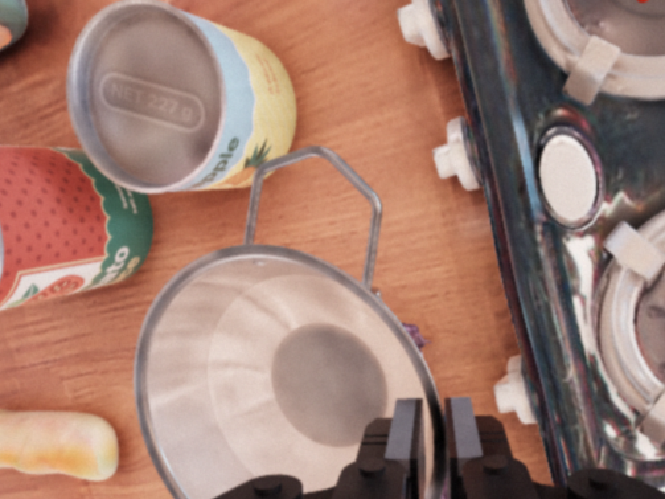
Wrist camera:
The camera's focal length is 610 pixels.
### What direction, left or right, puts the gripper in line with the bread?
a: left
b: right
a

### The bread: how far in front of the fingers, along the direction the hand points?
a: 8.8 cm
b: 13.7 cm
b

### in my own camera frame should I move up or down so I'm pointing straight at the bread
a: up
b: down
b

